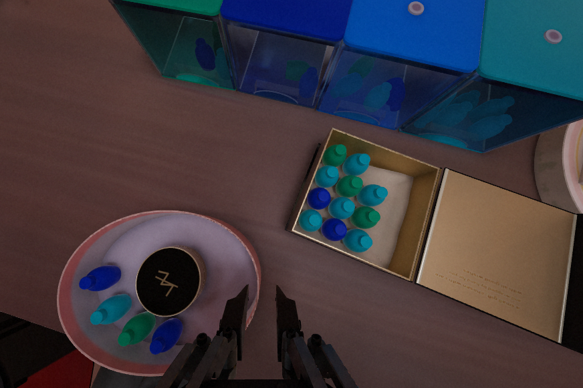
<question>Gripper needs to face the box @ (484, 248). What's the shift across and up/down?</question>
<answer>224 mm to the right, 22 mm up</answer>
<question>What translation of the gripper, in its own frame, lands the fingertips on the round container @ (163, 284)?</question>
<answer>111 mm to the left, 28 mm down, 54 mm forward</answer>
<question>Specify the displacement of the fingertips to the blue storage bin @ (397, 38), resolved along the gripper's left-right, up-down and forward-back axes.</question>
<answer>123 mm to the right, 220 mm up, 25 mm forward</answer>
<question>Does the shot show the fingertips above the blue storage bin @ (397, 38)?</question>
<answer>no</answer>
